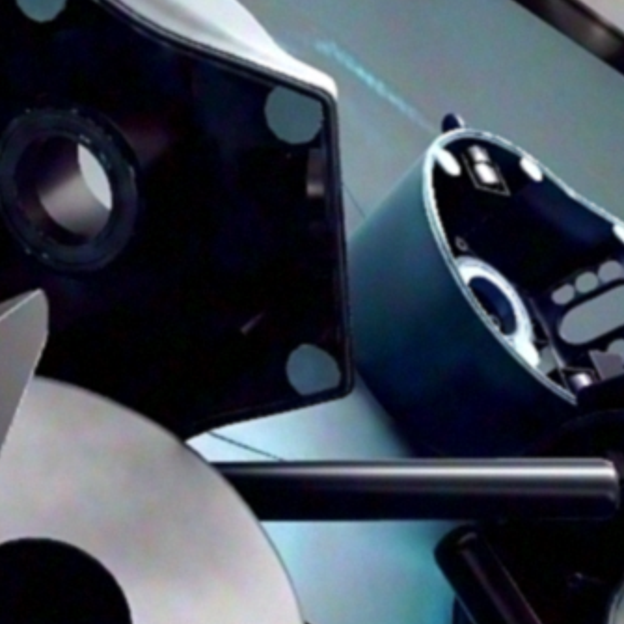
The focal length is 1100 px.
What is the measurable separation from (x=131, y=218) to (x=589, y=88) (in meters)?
0.51

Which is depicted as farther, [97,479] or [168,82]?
[168,82]

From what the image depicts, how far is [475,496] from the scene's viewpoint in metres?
0.25

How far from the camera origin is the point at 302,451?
35.7 centimetres

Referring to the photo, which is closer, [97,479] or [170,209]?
[97,479]

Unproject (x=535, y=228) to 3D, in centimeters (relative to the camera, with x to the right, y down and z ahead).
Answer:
(9.5, -3.5, 46.1)

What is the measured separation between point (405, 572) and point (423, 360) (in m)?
0.07

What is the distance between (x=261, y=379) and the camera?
23.9cm

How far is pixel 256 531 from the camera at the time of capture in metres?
0.23

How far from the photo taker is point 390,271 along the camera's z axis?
37.8 cm

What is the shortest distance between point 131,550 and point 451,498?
7.9 cm

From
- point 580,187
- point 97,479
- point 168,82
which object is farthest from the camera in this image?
point 580,187

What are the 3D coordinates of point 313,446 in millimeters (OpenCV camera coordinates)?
(1, 43, 362)

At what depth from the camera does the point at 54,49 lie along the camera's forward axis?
0.900 ft

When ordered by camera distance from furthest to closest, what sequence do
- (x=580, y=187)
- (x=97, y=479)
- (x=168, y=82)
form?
(x=580, y=187), (x=168, y=82), (x=97, y=479)

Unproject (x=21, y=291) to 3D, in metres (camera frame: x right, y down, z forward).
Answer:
(-0.080, -0.006, 0.307)

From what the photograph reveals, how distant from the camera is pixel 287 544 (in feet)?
1.09

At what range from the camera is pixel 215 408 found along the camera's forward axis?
9.22 inches

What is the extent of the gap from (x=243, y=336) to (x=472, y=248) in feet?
0.80

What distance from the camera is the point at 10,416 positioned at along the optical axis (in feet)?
0.47

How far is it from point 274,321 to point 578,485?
0.08 meters

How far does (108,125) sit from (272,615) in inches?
4.51
